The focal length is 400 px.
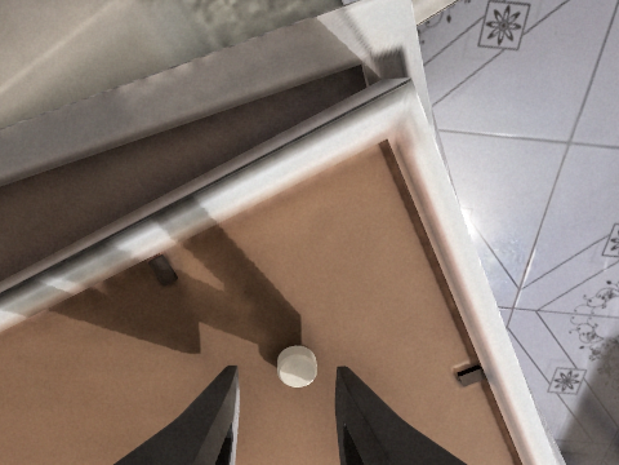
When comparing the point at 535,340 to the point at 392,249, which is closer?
the point at 392,249

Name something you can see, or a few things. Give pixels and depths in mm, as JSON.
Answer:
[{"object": "short white cylinder", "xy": [298, 371], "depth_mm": 114}]

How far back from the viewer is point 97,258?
10.1 cm

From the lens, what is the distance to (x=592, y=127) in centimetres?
99.0

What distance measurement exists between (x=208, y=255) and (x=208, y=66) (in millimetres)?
55

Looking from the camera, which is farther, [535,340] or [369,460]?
[535,340]

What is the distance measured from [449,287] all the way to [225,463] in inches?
2.81

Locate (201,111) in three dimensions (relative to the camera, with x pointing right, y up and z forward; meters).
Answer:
(-0.033, 0.036, 0.117)

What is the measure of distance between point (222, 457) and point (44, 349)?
0.065 m

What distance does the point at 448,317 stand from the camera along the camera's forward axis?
11.7 cm

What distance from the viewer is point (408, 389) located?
0.125 meters

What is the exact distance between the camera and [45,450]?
0.416ft

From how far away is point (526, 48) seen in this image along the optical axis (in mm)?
919

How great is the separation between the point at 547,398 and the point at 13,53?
1.516 meters

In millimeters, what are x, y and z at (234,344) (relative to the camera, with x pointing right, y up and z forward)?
(-23, -33, 116)

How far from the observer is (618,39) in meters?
0.926

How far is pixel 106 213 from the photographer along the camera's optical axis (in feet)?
0.428
